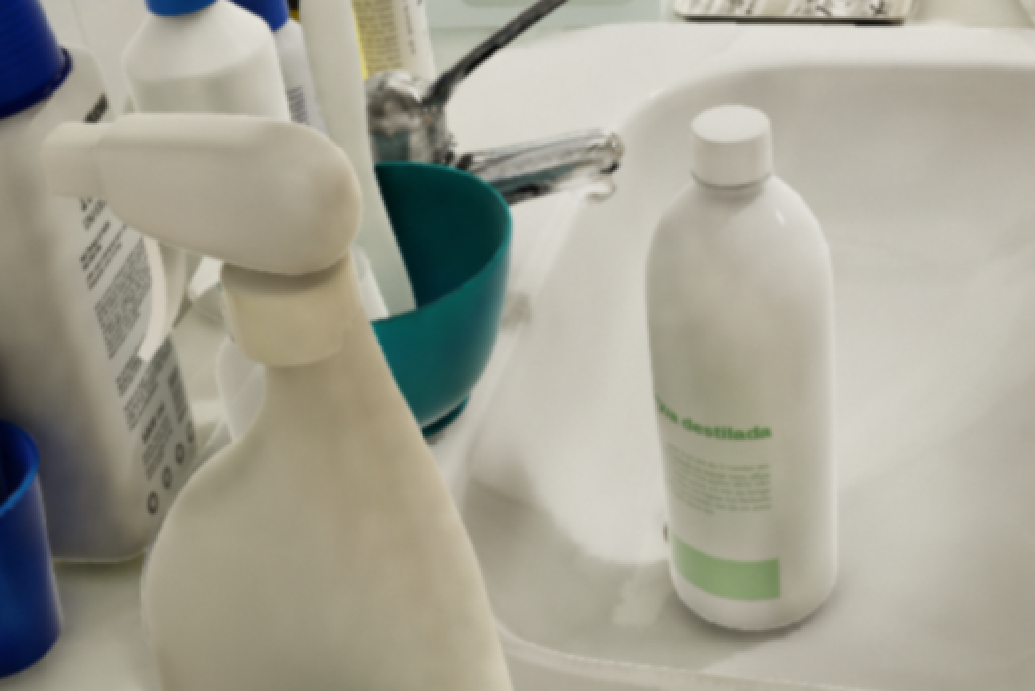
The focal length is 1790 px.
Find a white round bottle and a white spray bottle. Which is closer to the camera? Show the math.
White round bottle: at (723, 474), depth ≈ 78.1 cm
White spray bottle: at (343, 596), depth ≈ 49.3 cm
Compare the depths: 49.3 < 78.1
Closer: white spray bottle
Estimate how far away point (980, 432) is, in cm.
91.0
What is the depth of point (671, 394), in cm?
77.4
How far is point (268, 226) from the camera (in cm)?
44.1
